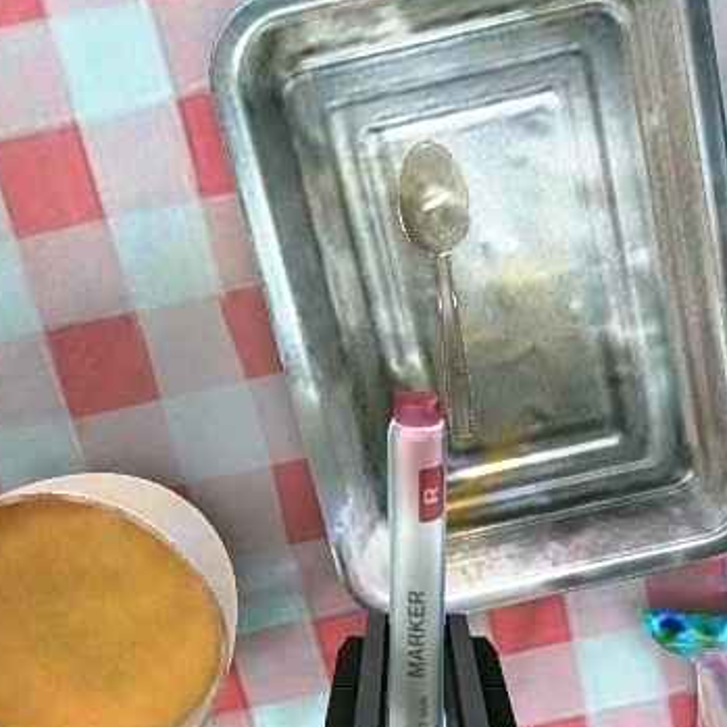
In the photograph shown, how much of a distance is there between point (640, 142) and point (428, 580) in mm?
183

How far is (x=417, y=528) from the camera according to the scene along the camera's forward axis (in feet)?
0.386

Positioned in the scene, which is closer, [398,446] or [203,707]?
[398,446]

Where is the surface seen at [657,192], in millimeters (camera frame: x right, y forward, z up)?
(124, 171, 72)

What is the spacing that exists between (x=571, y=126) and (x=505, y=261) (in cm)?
6.2

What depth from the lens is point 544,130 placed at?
0.563 ft

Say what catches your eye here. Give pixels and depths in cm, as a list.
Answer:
- bowl [67,673]: 19.9 cm
- spoon [428,184]: 17.9 cm

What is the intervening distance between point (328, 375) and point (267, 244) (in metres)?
0.058

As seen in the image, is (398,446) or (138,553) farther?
(138,553)

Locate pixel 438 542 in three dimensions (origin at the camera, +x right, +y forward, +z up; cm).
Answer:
(2.0, 12.0, -4.5)

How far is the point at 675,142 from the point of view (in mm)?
156

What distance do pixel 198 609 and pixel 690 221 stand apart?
0.794 ft

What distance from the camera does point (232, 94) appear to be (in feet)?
0.515

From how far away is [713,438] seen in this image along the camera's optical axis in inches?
7.41

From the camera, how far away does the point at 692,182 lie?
15.6 centimetres

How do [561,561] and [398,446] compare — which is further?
[561,561]

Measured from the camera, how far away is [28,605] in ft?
0.633

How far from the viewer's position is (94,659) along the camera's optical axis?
19.7 cm
